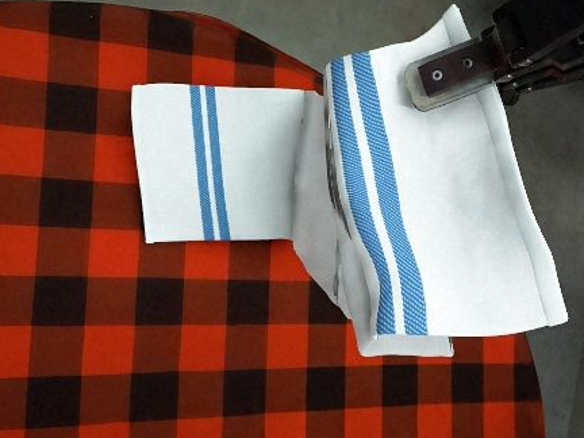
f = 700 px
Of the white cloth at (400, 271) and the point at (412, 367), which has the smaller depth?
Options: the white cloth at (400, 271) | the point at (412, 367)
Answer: the white cloth at (400, 271)
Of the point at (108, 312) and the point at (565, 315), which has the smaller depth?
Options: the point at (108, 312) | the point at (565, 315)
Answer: the point at (565, 315)
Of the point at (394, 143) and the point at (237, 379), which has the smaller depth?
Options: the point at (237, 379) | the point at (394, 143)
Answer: the point at (394, 143)
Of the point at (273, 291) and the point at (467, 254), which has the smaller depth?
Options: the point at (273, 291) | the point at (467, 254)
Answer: the point at (467, 254)
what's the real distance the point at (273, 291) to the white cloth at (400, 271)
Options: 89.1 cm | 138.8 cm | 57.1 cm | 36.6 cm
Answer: 36.6 cm
